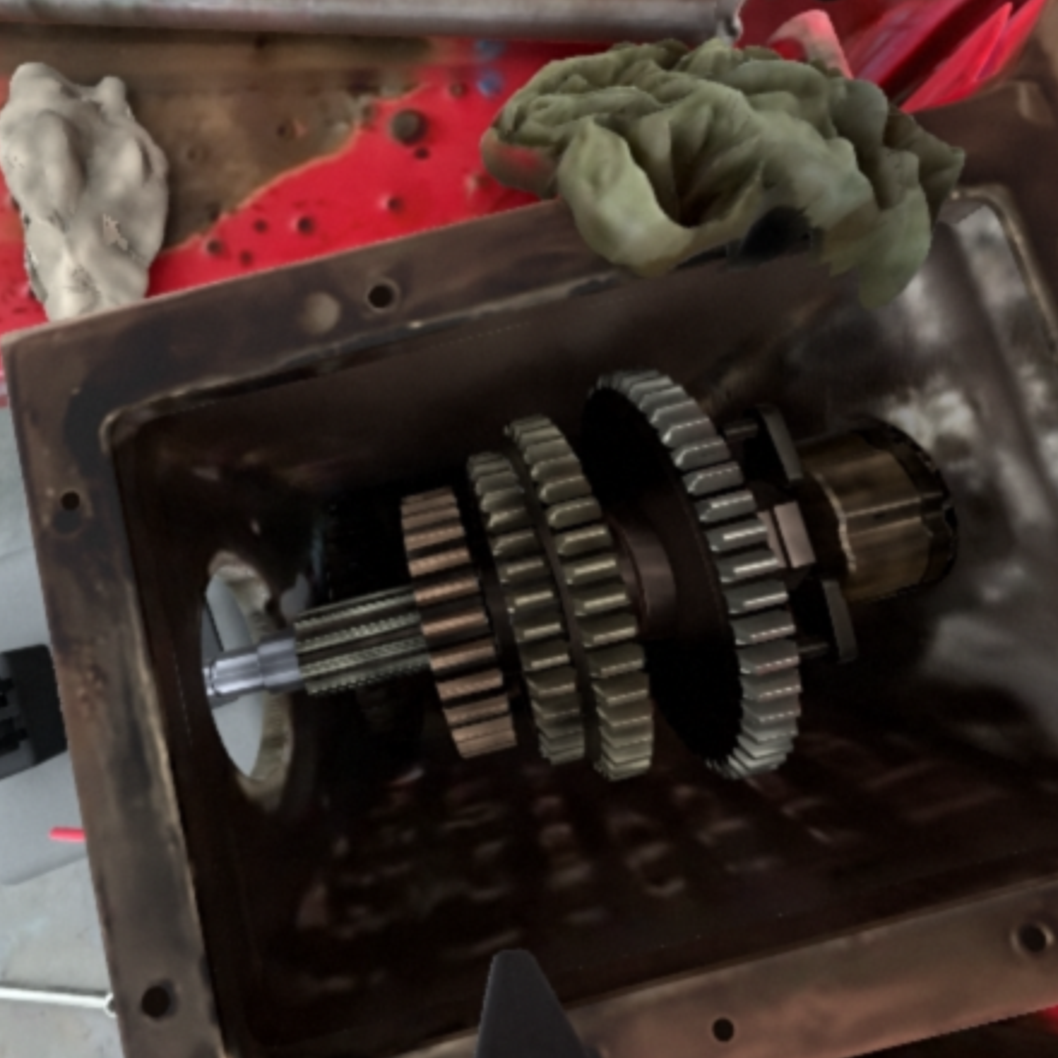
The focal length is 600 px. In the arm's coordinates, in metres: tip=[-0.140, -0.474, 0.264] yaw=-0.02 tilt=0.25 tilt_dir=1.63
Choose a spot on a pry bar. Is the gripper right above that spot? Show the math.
Pry bar: at (316, 10)
Where the gripper would land: (479, 690)
Error right in the image ≈ -0.072 m
Error up in the image ≈ 0.290 m
Image right, in the arm's axes = (cos(yaw), sin(yaw)) = (cos(-0.02), sin(-0.02)) = (1.000, -0.020)
Image up, in the arm's axes = (-sin(yaw), cos(yaw)) = (0.020, 1.000)
Move = error right × image right + error up × image up = -0.072 × (1.000, -0.020) + 0.290 × (0.020, 1.000) = (-0.066, 0.291) m
Goal = tip + move = (-0.140, -0.474) + (-0.066, 0.291) = (-0.206, -0.183) m
Length of the move = √((-0.066)² + 0.291²) = 0.298 m
Lined up (within 0.02 m)? 0.298 ≥ 0.02, so no
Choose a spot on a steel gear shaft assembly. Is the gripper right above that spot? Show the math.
Steel gear shaft assembly: at (566, 535)
Where the gripper would land: (479, 690)
Error right in the image ≈ 0.032 m
Error up in the image ≈ 0.064 m
Image right, in the arm's axes = (cos(yaw), sin(yaw)) = (cos(-0.02), sin(-0.02)) = (1.000, -0.020)
Image up, in the arm's axes = (-sin(yaw), cos(yaw)) = (0.020, 1.000)
Move = error right × image right + error up × image up = 0.032 × (1.000, -0.020) + 0.064 × (0.020, 1.000) = (0.033, 0.063) m
Goal = tip + move = (-0.140, -0.474) + (0.033, 0.063) = (-0.107, -0.411) m
Length of the move = √(0.033² + 0.063²) = 0.071 m
Lined up (within 0.02 m)? 0.071 ≥ 0.02, so no
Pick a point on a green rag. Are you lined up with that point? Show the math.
Green rag: at (619, 114)
Where the gripper would land: (479, 690)
Error right in the image ≈ 0.042 m
Error up in the image ≈ 0.196 m
Image right, in the arm's axes = (cos(yaw), sin(yaw)) = (cos(-0.02), sin(-0.02)) = (1.000, -0.020)
Image up, in the arm's axes = (-sin(yaw), cos(yaw)) = (0.020, 1.000)
Move = error right × image right + error up × image up = 0.042 × (1.000, -0.020) + 0.196 × (0.020, 1.000) = (0.046, 0.195) m
Goal = tip + move = (-0.140, -0.474) + (0.046, 0.195) = (-0.094, -0.279) m
Length of the move = √(0.046² + 0.195²) = 0.200 m
Lined up (within 0.02 m)? 0.200 ≥ 0.02, so no
